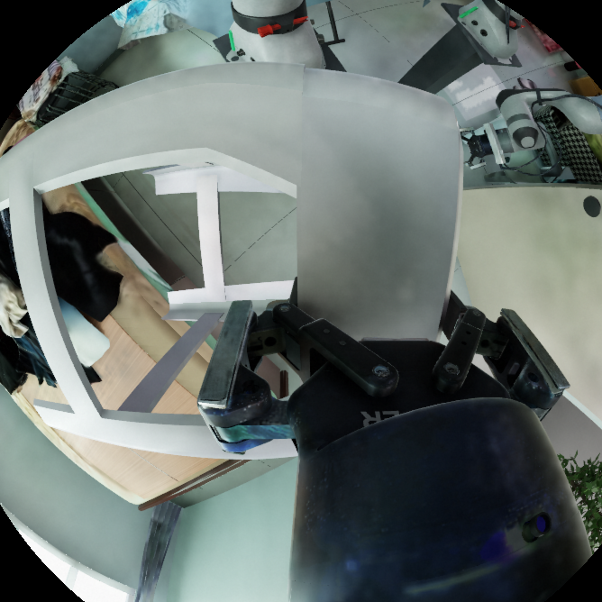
The camera depth at point 169,245 is 1.131 metres.
The camera sees point 168,269 at a depth of 1.068 metres.
Of the stool located at 407,146 and the jeans located at 41,375, nearest the camera position is the stool.
How much farther point 183,265 is than point 321,369 from the camera: 1.080 metres.
The direct distance between the stool located at 407,146 and the jeans located at 41,375 works out to 1.566 metres.
